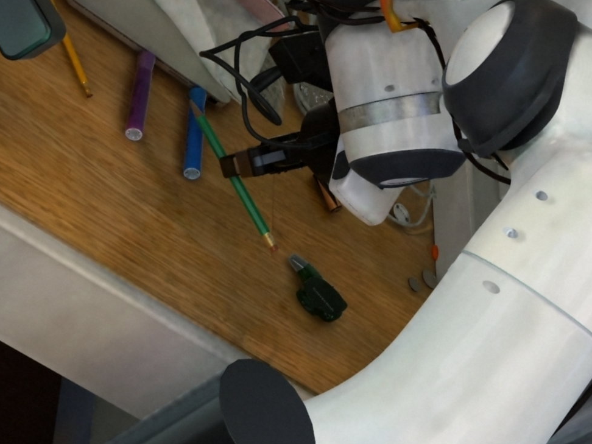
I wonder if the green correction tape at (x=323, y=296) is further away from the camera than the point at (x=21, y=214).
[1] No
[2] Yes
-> 2
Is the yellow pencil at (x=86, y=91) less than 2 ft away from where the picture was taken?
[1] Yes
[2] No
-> 2
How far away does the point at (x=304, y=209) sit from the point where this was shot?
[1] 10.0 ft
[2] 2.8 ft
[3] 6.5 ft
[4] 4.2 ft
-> 3
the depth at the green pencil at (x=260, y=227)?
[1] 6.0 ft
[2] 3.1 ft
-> 1
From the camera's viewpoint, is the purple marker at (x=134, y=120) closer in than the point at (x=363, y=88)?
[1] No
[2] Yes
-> 1
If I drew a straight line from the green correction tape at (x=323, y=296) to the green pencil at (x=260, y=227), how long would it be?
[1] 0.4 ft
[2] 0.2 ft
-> 1
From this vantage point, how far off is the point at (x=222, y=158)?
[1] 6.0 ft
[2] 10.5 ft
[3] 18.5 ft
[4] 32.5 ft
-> 1
